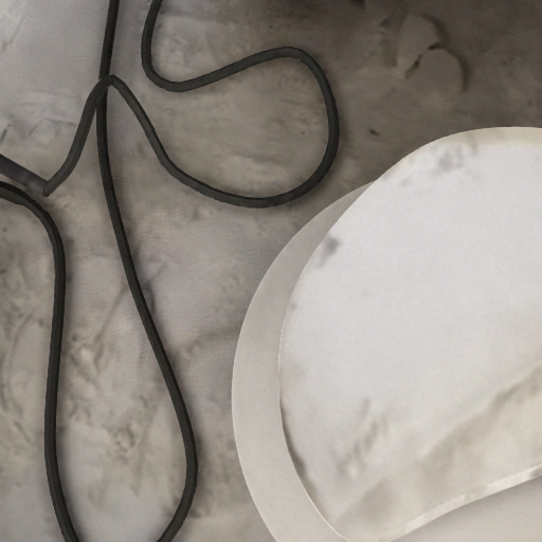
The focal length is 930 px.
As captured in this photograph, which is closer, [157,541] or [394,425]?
[394,425]

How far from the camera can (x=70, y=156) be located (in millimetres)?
539

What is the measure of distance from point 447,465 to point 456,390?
0.091 feet

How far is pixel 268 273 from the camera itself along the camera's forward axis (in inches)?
16.84

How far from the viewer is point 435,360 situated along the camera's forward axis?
345 millimetres

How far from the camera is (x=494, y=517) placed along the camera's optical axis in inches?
13.22

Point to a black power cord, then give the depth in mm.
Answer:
[113, 203], 575 mm

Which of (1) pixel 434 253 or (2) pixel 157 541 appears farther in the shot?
(2) pixel 157 541

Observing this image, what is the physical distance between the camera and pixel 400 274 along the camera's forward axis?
1.176 feet

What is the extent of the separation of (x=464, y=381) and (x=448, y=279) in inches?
1.56

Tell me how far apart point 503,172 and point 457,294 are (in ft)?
0.177

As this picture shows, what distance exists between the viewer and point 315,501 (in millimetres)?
333

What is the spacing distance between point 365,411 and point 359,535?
0.144 ft

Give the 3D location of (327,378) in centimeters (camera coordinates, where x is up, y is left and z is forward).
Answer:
(-4.0, -2.1, 34.7)

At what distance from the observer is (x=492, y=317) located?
13.70 inches

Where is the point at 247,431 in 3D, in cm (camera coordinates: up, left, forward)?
(-6.9, 1.0, 40.3)

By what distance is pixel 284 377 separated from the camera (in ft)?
1.147

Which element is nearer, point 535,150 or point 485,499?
point 485,499
